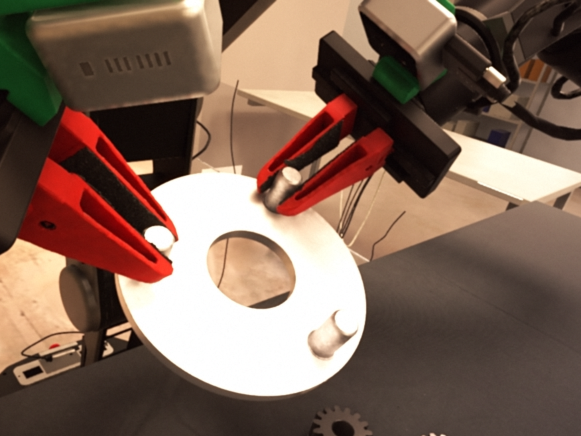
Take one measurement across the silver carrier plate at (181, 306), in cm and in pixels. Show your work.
Real size ≈ 13.5 cm
Edge pixels: (171, 180), (305, 392)
Size in pixels = sqrt((305 - 171)^2 + (392 - 180)^2) = 251 px
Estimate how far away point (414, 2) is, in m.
0.198
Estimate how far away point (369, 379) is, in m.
0.387
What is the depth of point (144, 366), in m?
0.355
